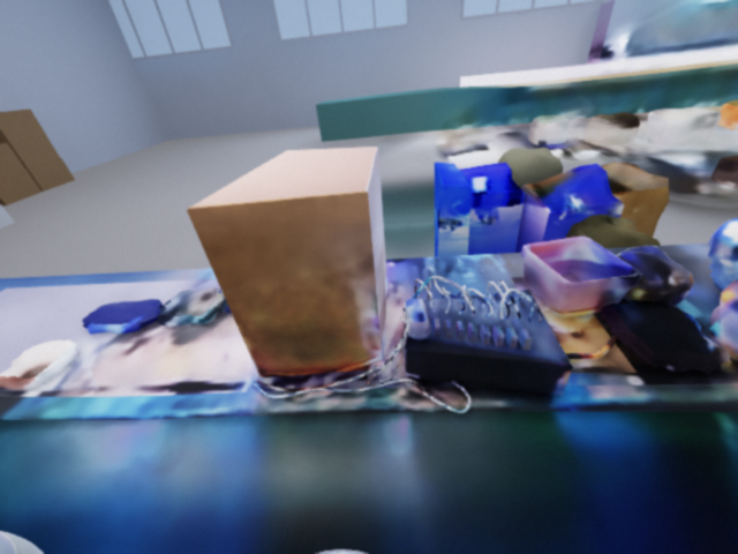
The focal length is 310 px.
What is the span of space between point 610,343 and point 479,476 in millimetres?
356

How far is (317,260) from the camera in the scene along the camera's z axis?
17.44 inches

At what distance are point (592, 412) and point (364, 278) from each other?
0.40 m

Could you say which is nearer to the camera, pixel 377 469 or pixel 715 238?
pixel 377 469

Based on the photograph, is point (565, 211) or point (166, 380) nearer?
point (166, 380)

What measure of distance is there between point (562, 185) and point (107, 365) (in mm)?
1747

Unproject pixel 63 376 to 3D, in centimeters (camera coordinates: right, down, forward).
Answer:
(-62.2, 20.3, 63.4)

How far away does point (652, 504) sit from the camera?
0.37m

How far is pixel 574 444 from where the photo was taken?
435mm

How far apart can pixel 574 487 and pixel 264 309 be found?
0.49 m

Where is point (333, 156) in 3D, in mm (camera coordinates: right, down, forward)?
(-64, -218, 562)

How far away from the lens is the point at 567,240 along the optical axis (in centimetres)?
71.0

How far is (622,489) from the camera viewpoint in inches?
15.22

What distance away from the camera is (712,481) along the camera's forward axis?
1.263ft

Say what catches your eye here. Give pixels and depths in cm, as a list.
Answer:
- pink container [554,276]: 60.8 cm

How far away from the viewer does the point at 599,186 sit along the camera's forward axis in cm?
137.7

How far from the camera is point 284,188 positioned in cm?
42.8

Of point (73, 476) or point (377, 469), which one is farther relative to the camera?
point (73, 476)
